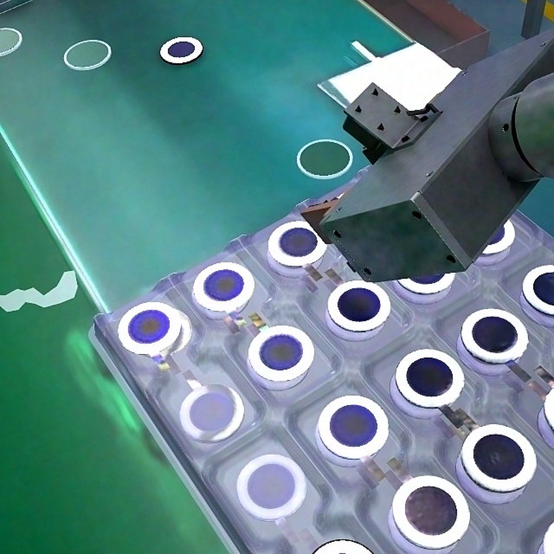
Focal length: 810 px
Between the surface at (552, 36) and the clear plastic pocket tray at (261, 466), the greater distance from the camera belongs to the clear plastic pocket tray at (261, 466).
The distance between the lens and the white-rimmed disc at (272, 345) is 52.5 cm.
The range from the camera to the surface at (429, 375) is 50.2 cm.
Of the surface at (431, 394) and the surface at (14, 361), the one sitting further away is the surface at (14, 361).
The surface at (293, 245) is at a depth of 57.8 cm.
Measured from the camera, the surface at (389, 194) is 38.6 cm away.
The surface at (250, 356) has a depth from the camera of 52.1 cm.
